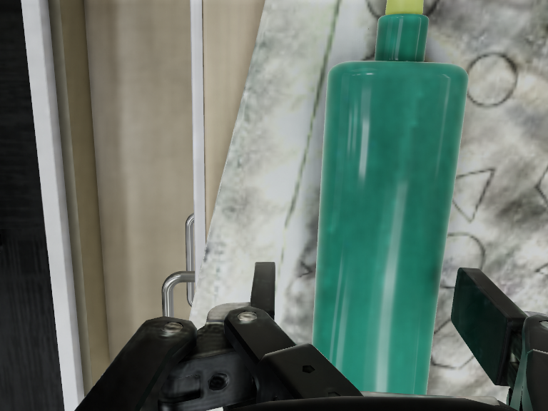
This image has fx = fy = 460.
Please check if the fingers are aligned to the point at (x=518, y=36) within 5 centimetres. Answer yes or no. no
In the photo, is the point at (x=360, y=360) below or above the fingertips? below
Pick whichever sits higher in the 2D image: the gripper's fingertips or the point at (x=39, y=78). the point at (x=39, y=78)
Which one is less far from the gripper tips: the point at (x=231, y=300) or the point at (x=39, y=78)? point at (x=231, y=300)
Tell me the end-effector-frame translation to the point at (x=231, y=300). left 5.0 centimetres; down 1.7 centimetres; forward 1.8 centimetres
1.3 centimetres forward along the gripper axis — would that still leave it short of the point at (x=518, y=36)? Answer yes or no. yes
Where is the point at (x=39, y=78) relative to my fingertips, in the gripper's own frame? left 27.7 centimetres; up 7.1 centimetres; forward 33.5 centimetres
